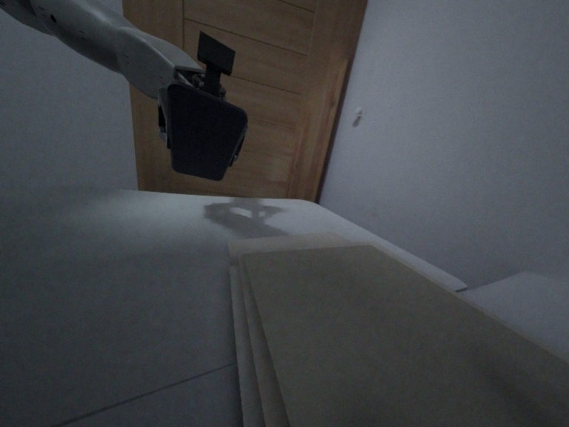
Give me the range from the camera to the spot at (314,403). In centimetres, please.
Answer:
~7.1 cm
If you measured straight from the spot at (141,35) to the phone at (219,127) with a ruler, what would you get (centimetres)?
Answer:
~30.9 cm
What's the difference between how far the phone at (219,127) is and how far the spot at (391,426) is from the camera (centimetres)?
Answer:
~10.8 cm
I'm checking: the spot at (141,35) further than 10 cm from the camera?
Answer:
Yes
Estimate, in the real 3D scene, the distance from the spot at (314,403) to the spot at (391,426). In centimetres, please.
Answer:
~3.1 cm
